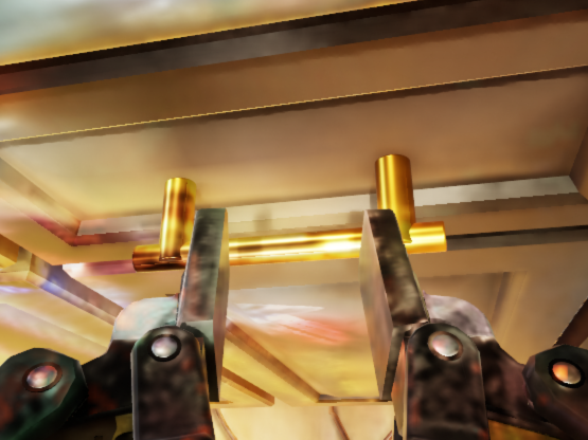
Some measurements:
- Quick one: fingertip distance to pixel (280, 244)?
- 6.6 cm
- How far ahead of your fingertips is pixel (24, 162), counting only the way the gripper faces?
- 8.8 cm
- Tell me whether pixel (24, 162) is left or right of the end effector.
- Left
